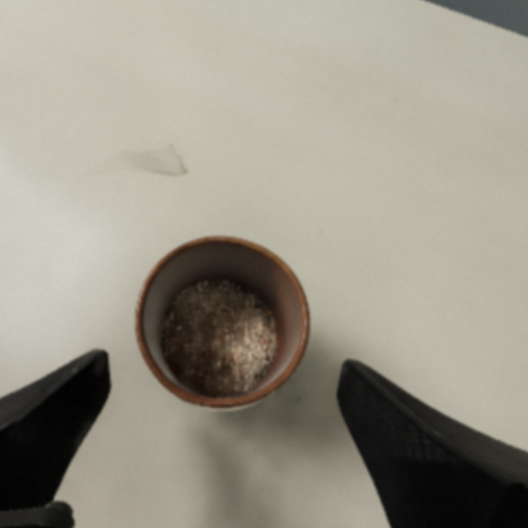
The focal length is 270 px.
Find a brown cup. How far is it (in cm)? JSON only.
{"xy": [231, 347], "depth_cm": 14.3}
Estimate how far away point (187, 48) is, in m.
0.263
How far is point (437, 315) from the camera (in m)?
0.194
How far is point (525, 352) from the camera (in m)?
0.189
